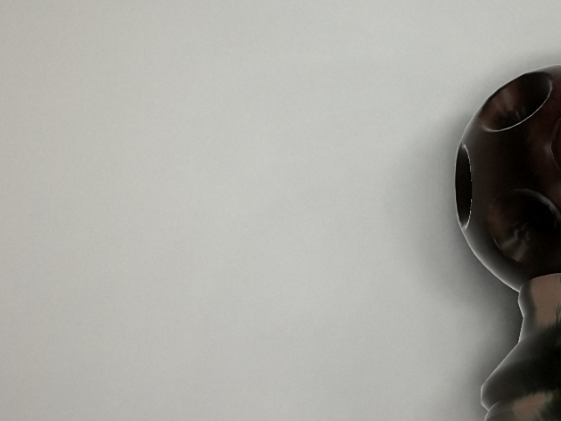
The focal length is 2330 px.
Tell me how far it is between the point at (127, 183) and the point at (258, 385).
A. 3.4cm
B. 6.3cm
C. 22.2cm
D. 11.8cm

A

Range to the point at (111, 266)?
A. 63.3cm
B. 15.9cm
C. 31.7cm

C

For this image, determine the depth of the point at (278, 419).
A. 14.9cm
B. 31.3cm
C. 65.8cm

B

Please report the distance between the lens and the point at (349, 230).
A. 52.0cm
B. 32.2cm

B

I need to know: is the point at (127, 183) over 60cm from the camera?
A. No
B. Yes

A

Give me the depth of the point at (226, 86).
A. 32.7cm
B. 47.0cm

A

